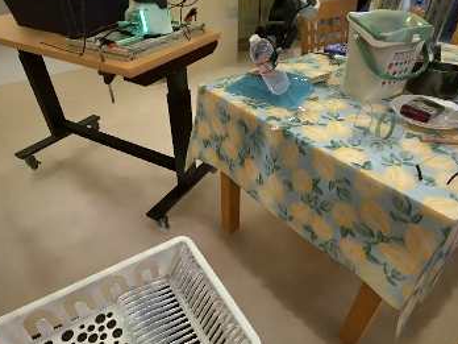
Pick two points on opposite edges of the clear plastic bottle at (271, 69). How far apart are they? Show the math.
True span ≈ 17.2 cm
Edges: (257, 43), (283, 92)
Apparent span = sqrt((283 - 257)^2 + (92 - 43)^2) = 55 px
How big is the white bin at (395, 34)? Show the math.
True span ≈ 27.8 cm
Edges: (346, 53), (428, 60)
Apparent span = sqrt((428 - 346)^2 + (60 - 53)^2) = 82 px
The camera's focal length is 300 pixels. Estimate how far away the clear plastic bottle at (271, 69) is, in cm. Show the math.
Distance = focal length * true span / apparent span = 300 * 17.2 / 55 = 93.8 cm
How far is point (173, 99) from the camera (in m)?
1.347
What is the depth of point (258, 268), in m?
1.413
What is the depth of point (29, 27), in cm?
140.5
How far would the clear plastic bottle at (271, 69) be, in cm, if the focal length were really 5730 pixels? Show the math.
Distance = focal length * true span / apparent span = 5730 * 17.2 / 55 = 1791.9 cm
